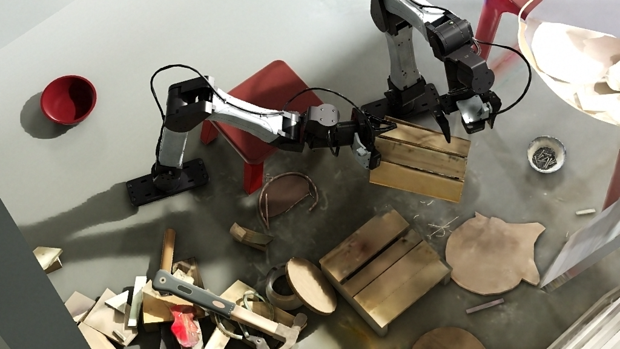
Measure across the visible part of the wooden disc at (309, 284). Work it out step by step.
True span ≈ 15.6 cm
Edges: (287, 262), (334, 309)
Span in pixels = √((334 − 287)² + (309 − 262)²) = 66 px
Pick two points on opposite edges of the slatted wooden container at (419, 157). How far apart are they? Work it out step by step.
True span ≈ 15.4 cm
Edges: (412, 191), (427, 127)
Span in pixels = √((427 − 412)² + (191 − 127)²) = 66 px
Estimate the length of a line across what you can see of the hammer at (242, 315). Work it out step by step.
True span ≈ 35.1 cm
Edges: (152, 287), (299, 333)
Span in pixels = √((299 − 152)² + (333 − 287)²) = 154 px
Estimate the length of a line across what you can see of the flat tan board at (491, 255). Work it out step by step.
True span ≈ 21.0 cm
Edges: (446, 247), (534, 263)
Span in pixels = √((534 − 446)² + (263 − 247)²) = 89 px
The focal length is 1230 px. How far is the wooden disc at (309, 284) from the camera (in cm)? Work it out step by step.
Depth = focal length × true span ÷ span in pixels = 1230 × 15.6 ÷ 66 = 290.7 cm
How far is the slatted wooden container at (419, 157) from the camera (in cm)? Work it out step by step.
Depth = focal length × true span ÷ span in pixels = 1230 × 15.4 ÷ 66 = 287.0 cm
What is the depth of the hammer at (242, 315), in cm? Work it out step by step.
Depth = focal length × true span ÷ span in pixels = 1230 × 35.1 ÷ 154 = 280.3 cm
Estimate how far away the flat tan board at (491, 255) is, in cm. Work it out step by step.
Depth = focal length × true span ÷ span in pixels = 1230 × 21.0 ÷ 89 = 290.2 cm
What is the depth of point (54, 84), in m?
3.159
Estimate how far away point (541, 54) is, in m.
2.544
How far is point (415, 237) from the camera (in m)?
2.884
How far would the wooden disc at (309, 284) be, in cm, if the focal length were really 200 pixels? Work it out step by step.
Depth = focal length × true span ÷ span in pixels = 200 × 15.6 ÷ 66 = 47.3 cm
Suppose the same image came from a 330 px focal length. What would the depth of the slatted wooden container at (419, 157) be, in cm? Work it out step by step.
Depth = focal length × true span ÷ span in pixels = 330 × 15.4 ÷ 66 = 77.0 cm
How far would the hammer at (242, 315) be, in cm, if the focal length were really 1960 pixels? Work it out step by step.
Depth = focal length × true span ÷ span in pixels = 1960 × 35.1 ÷ 154 = 446.7 cm
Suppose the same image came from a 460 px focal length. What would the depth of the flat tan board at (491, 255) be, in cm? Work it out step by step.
Depth = focal length × true span ÷ span in pixels = 460 × 21.0 ÷ 89 = 108.5 cm
